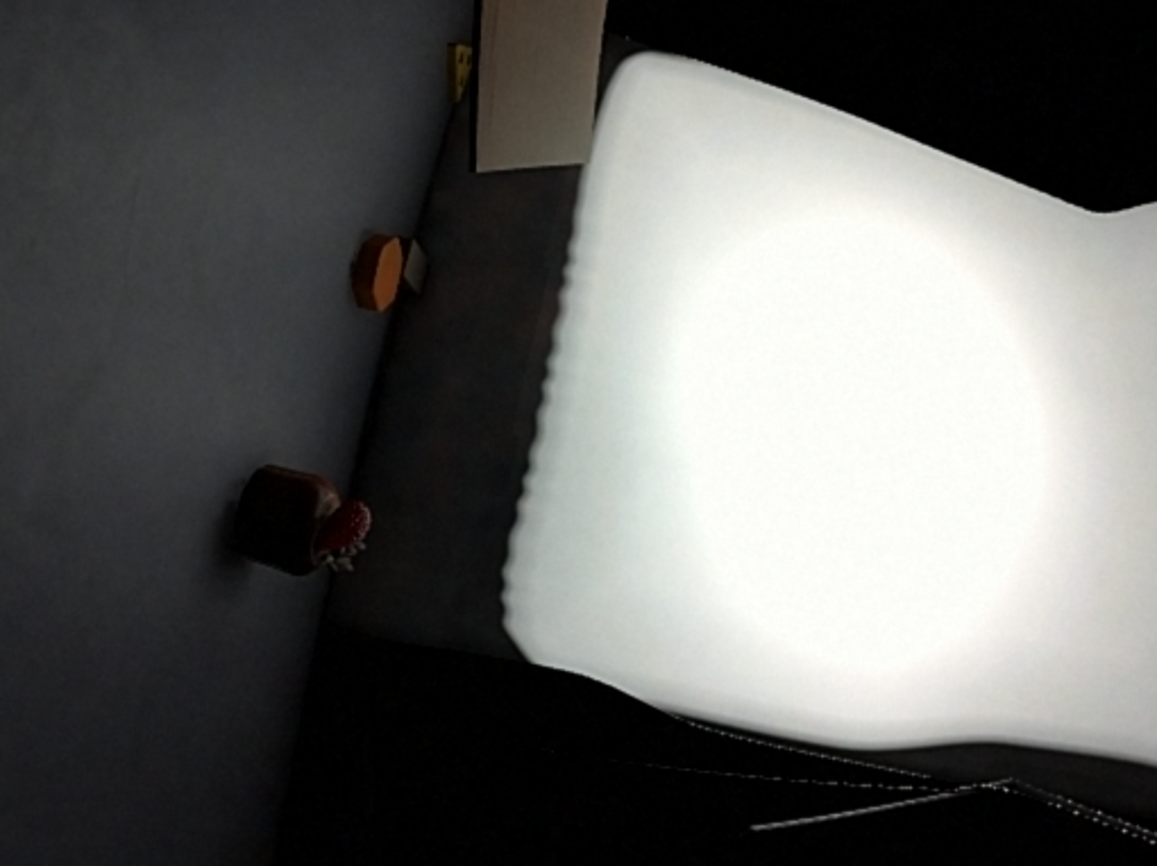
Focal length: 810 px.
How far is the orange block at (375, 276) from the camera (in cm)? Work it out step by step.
True size ~ 5.0 cm
Edge pixels: (368, 310), (385, 235)
Size in pixels = sqrt((385 - 368)**2 + (310 - 235)**2) = 77 px
Distance = focal length * true size / size in pixels = 810 * 5.0 / 77 = 52.6 cm
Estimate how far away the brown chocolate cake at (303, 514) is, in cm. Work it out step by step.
True size ~ 5.6 cm
Edge pixels: (290, 574), (312, 474)
Size in pixels = sqrt((312 - 290)**2 + (574 - 474)**2) = 102 px
Distance = focal length * true size / size in pixels = 810 * 5.6 / 102 = 44.5 cm
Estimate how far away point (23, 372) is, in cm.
22.4
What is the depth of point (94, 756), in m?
0.298
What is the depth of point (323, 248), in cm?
44.3
